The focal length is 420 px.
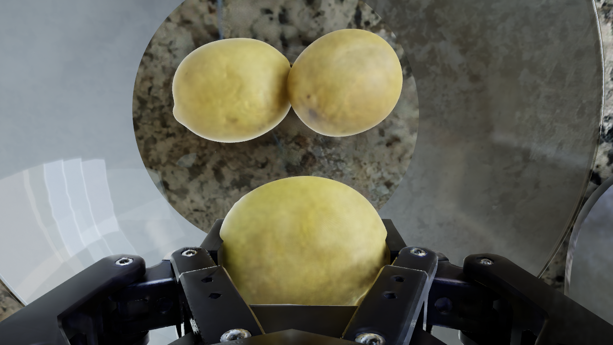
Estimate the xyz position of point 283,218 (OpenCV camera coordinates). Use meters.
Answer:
(-0.008, 0.015, 0.138)

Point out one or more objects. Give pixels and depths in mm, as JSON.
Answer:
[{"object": "yellow lemon", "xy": [215, 72], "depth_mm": 212}]

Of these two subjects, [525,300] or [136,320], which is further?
[136,320]

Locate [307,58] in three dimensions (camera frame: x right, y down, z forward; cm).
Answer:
(0.1, -5.7, 21.1)

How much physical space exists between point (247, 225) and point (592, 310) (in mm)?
257

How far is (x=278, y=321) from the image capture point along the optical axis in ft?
0.321

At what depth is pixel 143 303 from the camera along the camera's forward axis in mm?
126

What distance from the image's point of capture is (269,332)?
0.094 m

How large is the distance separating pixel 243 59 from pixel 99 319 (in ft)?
0.463

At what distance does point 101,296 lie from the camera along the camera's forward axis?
0.110 m

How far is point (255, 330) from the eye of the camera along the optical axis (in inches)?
3.23

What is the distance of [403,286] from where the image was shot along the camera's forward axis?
0.101m

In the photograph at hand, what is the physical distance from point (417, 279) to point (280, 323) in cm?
3.5

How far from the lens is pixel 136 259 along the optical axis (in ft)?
0.417

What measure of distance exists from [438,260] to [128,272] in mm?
97

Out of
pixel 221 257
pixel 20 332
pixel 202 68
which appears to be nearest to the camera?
pixel 20 332

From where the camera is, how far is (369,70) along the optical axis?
8.13 inches

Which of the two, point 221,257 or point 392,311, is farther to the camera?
point 221,257
